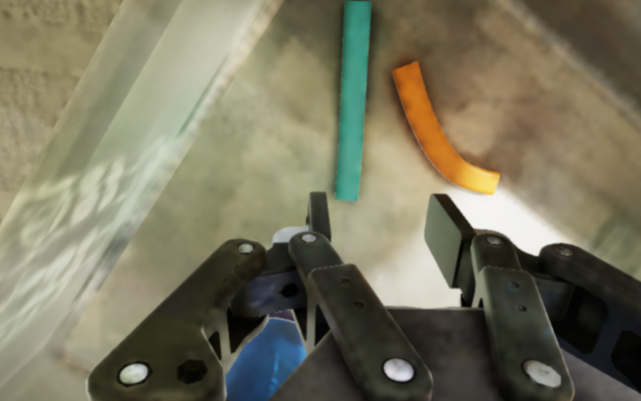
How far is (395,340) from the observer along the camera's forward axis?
0.077 metres

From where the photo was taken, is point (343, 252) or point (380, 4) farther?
point (343, 252)

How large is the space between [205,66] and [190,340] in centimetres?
17.4

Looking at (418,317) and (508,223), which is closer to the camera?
(418,317)

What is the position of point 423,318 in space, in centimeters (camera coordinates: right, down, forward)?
(2.4, 2.7, 9.4)

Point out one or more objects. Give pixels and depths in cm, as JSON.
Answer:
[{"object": "teal strip", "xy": [357, 20], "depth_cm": 24.2}, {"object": "orange curved strip", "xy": [407, 92], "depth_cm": 25.2}]

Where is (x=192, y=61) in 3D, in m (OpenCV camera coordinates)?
(-0.061, -0.066, 0.194)

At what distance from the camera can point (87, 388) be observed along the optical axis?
0.072 metres

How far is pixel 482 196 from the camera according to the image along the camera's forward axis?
11.07 inches

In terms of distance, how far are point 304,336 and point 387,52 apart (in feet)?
0.646

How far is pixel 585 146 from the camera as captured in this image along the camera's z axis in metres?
0.273

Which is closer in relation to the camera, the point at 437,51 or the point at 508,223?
the point at 437,51

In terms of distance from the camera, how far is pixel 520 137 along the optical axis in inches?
10.66

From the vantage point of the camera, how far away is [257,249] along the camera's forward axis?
0.379 ft

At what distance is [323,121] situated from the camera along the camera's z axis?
0.265 metres

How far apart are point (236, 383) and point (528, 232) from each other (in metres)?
0.220

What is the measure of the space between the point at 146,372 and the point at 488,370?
6.5cm

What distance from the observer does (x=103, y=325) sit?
0.300 metres
